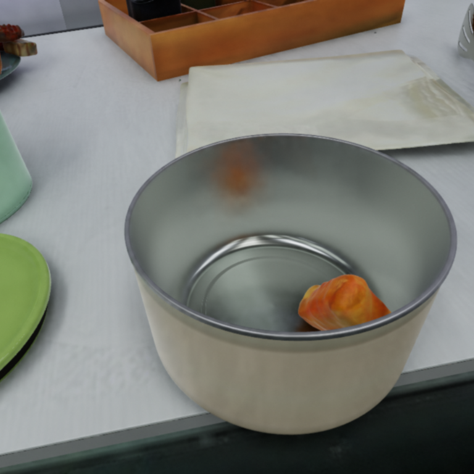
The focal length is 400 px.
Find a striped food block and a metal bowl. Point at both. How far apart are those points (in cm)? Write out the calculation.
Striped food block: pixel (20, 46), depth: about 49.6 cm
Metal bowl: pixel (287, 213), depth: about 20.8 cm
Gap in the image plane: about 35.0 cm
Depth gap = 49.6 - 20.8 = 28.8 cm
Straight-line distance = sqrt(gap in the image plane^2 + depth gap^2) = sqrt(35.0^2 + 28.8^2) = 45.3 cm
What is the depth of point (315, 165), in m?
0.189
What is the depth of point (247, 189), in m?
0.203
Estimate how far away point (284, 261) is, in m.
0.205
